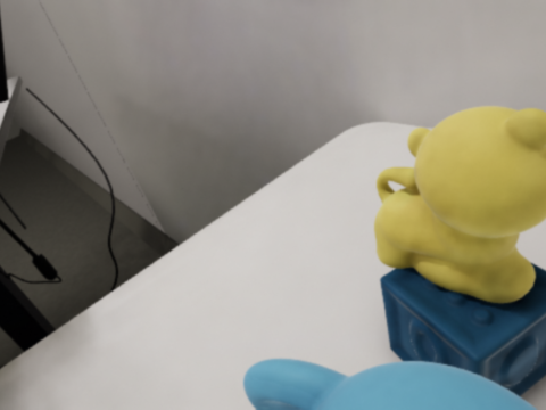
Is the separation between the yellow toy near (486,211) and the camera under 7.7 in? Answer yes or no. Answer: yes
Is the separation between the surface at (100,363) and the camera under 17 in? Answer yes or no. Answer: yes
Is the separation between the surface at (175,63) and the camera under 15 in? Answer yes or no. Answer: no
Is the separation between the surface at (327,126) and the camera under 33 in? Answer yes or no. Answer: yes
